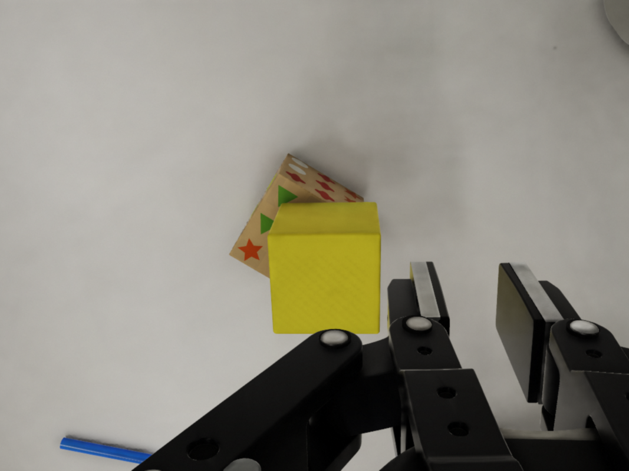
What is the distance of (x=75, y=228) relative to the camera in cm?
36.6

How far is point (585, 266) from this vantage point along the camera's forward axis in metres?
0.351

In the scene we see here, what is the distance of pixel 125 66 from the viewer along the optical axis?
1.083 ft

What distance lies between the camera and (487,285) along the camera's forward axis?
36.0 centimetres

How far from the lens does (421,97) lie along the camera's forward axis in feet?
1.064

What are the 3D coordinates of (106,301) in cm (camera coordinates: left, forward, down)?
(13.8, 38.2, 4.4)

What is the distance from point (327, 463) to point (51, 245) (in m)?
0.312

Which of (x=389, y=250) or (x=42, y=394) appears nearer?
(x=389, y=250)

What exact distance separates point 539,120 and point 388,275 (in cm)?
12.8

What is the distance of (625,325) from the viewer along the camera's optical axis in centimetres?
36.3

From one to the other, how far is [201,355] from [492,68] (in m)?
0.259

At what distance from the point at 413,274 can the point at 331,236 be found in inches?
3.70

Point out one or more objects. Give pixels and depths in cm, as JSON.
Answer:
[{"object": "blue stick", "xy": [98, 447], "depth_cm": 41.6}, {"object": "yellow cube", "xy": [337, 244], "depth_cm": 24.6}]

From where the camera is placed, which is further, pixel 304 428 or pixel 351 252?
pixel 351 252

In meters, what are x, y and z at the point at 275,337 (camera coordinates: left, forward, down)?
(0.026, 0.383, 0.069)

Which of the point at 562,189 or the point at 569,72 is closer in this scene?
the point at 569,72

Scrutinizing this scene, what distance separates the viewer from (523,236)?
348 millimetres

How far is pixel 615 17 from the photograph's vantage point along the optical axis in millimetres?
286
